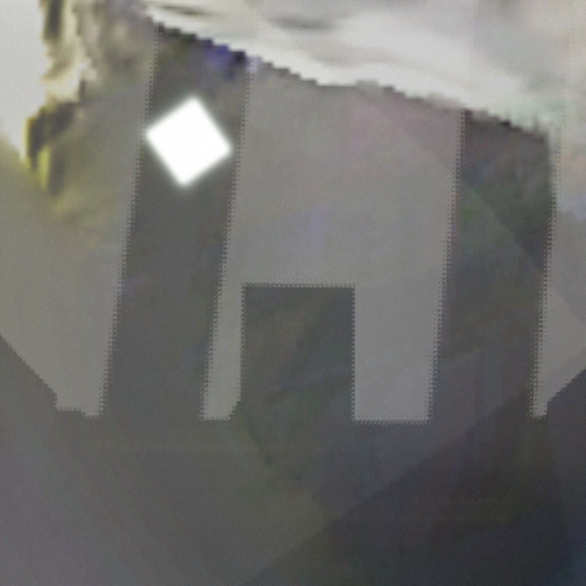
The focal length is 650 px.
[request] Let me know the depth of the spot at (346, 154). Give it in centimeters.
[reply] approximately 6.9 centimeters
[request] Estimate how far from the lens the spot at (540, 234) is. Give it in centimeters.
[reply] approximately 6.8 centimeters
[request] Find the distance between the spot at (491, 110) and the camera. Give it in centimeters.
[reply] approximately 6.9 centimeters
[request] is the camera less than 11 centimeters away from the spot at (511, 200)
[reply] yep
